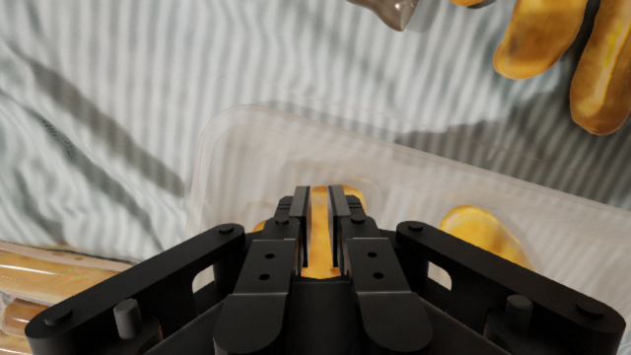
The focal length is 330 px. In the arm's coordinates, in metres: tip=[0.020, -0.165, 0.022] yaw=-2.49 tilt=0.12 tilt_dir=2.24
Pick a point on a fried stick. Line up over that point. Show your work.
Fried stick: pixel (527, 31)
Where the gripper would land: (318, 150)
Gap right in the picture: about 0.122 m
Gap up in the picture: about 0.072 m
Picture right, in the arm's axes = (cos(yaw), sin(yaw)) = (cos(-2.49), sin(-2.49)) = (-0.795, -0.606)
Picture up, in the arm's axes = (-sin(yaw), cos(yaw)) = (0.606, -0.795)
Move = gap right * picture right + gap up * picture up = 0.122 * (-0.795, -0.606) + 0.072 * (0.606, -0.795) = (-0.053, -0.131) m
Goal = tip + move = (0.020, -0.165) + (-0.053, -0.131) = (-0.033, -0.296) m
Distance to move = sqrt((-0.053)^2 + (-0.131)^2) = 0.141 m
Lined up to begin with (within 0.02 m)? 0.141 >= 0.02, so no
